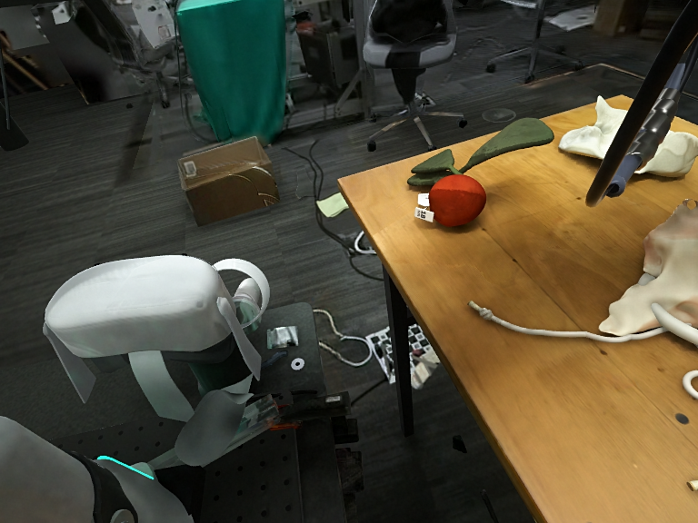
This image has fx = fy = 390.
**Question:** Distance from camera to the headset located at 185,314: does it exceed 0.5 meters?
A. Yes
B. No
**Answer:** B.

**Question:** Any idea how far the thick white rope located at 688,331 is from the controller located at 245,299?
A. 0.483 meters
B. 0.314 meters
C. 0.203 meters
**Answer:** A.

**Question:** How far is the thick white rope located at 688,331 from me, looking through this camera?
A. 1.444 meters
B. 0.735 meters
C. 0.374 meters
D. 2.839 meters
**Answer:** C.

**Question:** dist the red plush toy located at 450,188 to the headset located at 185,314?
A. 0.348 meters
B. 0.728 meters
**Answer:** A.

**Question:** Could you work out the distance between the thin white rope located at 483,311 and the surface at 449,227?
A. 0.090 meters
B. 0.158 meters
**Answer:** B.

